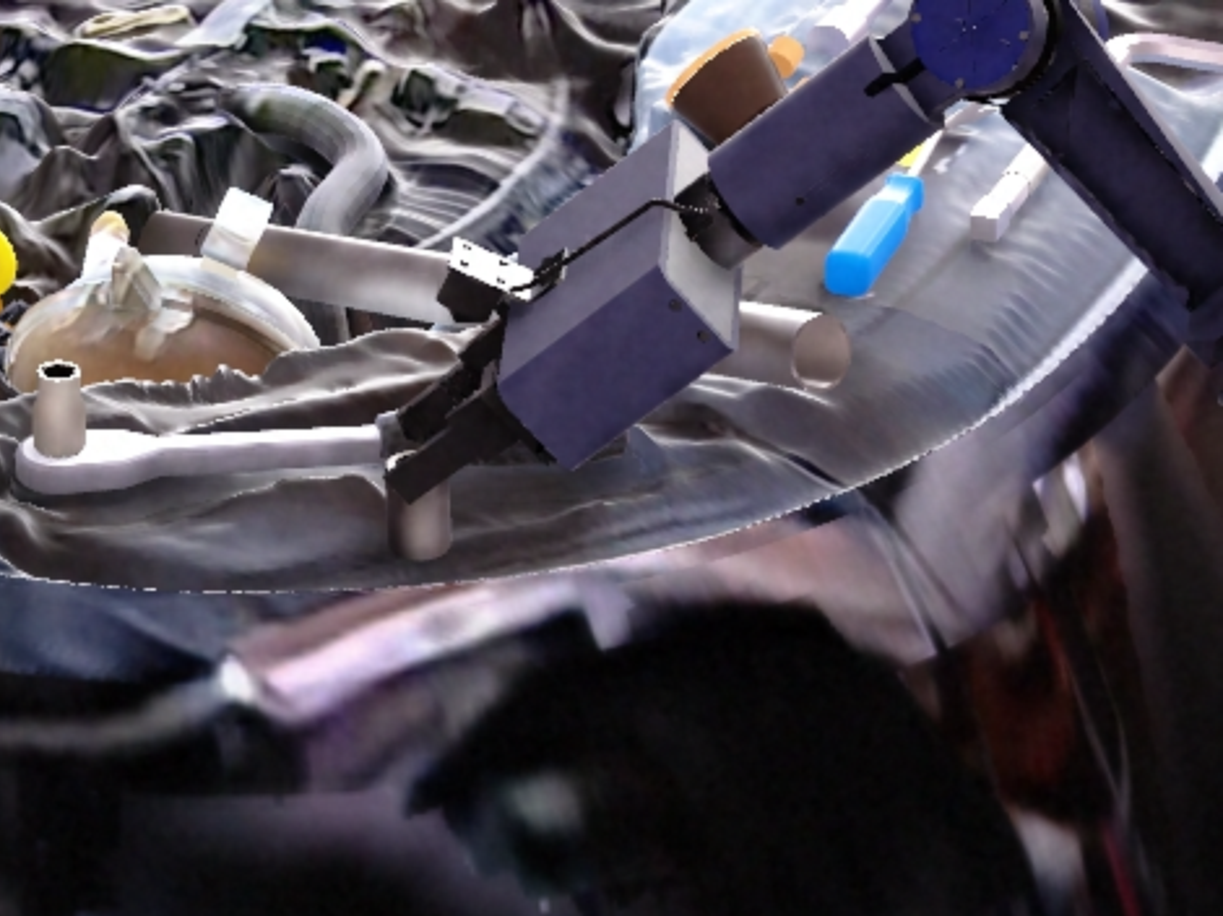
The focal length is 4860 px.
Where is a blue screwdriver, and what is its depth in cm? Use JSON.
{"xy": [862, 266], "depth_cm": 218.4}
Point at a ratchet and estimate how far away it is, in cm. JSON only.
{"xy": [131, 459], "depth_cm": 200.9}
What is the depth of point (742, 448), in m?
2.078
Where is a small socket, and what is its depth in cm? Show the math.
Pixel: (50, 409)
Edges: (58, 362), (58, 457)
Apparent size = 457 - 362 = 95 px
Real size ≈ 3.9 cm
Depth = focal length * real size / apparent size = 4860 * 3.9 / 95 = 199.5 cm
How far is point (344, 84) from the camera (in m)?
2.593
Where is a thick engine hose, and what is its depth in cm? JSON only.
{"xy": [264, 110], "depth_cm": 251.3}
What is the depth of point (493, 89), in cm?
260.0
